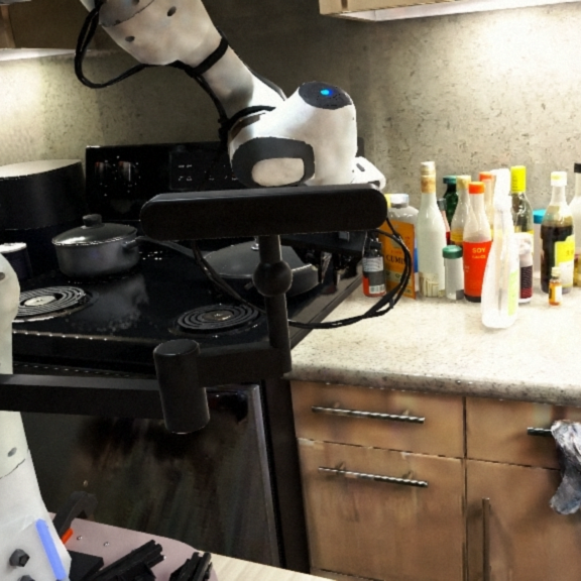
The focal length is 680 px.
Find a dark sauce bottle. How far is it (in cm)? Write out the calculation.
Location: (561, 245)
Edge pixels: (539, 233), (574, 233)
Apparent size = 574 - 539 = 35 px
Physical size ≈ 7.0 cm
Depth = focal length * physical size / apparent size = 680 * 7.0 / 35 = 136.0 cm
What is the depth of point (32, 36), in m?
1.621
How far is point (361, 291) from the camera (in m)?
1.554
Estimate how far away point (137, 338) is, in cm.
119.0
